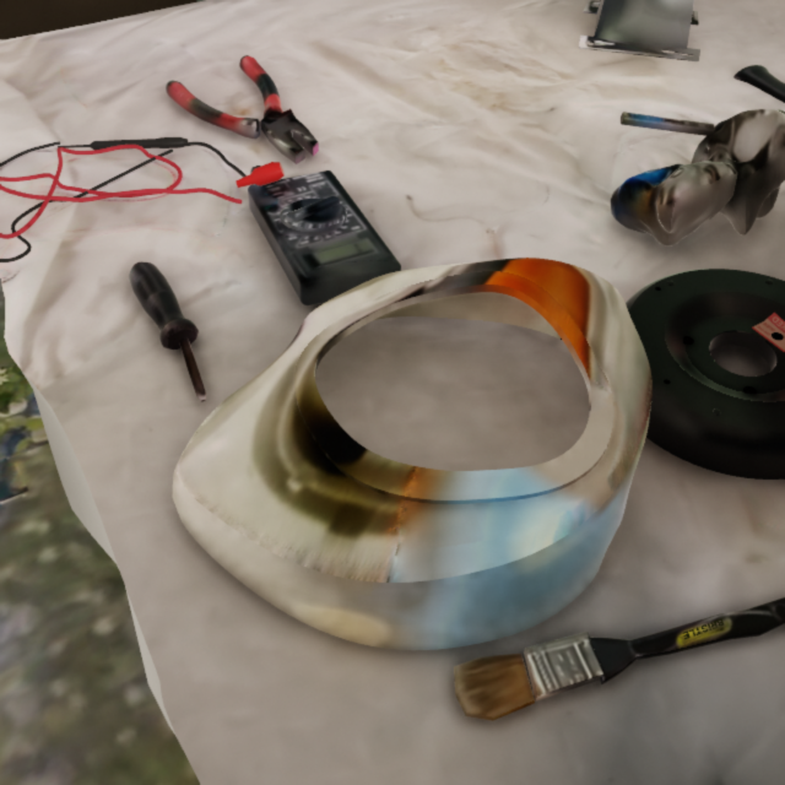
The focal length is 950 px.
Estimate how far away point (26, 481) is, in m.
1.42
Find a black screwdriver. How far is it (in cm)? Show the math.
Location: (169, 315)
Endpoints: (159, 338), (188, 320)
Size in pixels = √((188 − 159)² + (338 − 320)²) = 34 px
Real size ≈ 2.2 cm
Depth = focal length × real size / size in pixels = 950 × 2.2 / 34 = 61.5 cm
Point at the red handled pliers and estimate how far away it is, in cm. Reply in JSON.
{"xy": [283, 126], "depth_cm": 78.6}
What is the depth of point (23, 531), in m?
1.35
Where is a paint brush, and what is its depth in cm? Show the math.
Location: (491, 692)
Endpoints: (456, 698), (727, 612)
Size in pixels = √((727 − 456)² + (698 − 612)²) = 284 px
Real size ≈ 14.6 cm
Depth = focal length × real size / size in pixels = 950 × 14.6 / 284 = 48.8 cm
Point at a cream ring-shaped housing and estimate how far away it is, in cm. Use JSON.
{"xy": [324, 568], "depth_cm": 44.4}
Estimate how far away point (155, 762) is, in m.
1.12
